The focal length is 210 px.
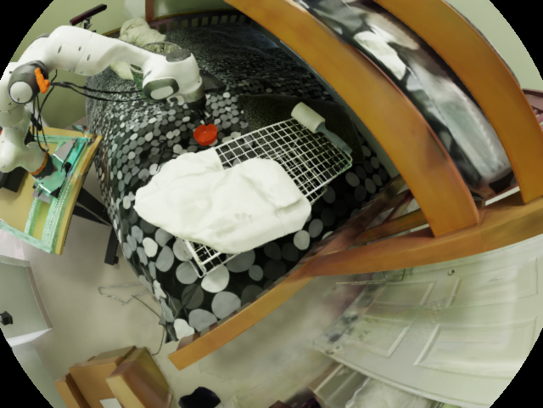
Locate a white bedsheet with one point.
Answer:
[231, 202]

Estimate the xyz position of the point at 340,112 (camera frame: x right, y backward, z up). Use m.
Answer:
(0.414, -1.101, 0.546)

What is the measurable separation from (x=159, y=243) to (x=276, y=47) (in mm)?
1722

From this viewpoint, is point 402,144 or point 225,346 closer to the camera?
point 402,144

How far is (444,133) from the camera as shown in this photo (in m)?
0.202

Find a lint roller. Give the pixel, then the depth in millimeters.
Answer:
[300, 110], 610 millimeters

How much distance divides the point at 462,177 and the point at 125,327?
1885 millimetres

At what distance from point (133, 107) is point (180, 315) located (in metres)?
1.049

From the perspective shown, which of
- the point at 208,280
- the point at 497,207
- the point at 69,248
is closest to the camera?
the point at 497,207

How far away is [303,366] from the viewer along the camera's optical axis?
4.442ft

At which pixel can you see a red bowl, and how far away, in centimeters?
(210, 130), 95.3 centimeters

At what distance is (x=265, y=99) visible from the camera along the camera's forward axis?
0.956 metres

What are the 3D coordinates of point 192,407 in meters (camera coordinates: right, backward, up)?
(-0.605, -0.929, -1.549)

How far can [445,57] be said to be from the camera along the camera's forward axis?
0.141 meters

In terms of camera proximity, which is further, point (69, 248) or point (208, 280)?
point (69, 248)

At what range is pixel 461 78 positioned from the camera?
13.9 centimetres

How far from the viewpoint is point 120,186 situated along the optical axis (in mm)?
752

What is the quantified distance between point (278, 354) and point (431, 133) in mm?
1734

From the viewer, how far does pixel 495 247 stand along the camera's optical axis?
0.533ft

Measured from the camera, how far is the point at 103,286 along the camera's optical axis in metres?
1.106
